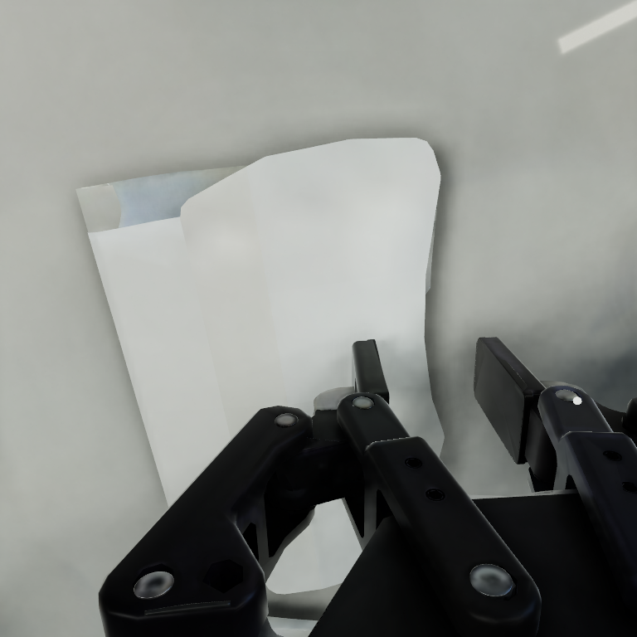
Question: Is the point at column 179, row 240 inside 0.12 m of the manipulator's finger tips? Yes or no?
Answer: Yes

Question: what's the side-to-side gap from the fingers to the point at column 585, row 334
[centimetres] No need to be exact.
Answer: 6 cm to the right, approximately.

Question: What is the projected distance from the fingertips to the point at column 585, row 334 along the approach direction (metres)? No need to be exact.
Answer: Estimated 0.02 m.

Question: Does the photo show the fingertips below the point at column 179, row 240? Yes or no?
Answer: Yes.

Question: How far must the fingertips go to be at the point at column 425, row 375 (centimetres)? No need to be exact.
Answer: Distance is 1 cm.

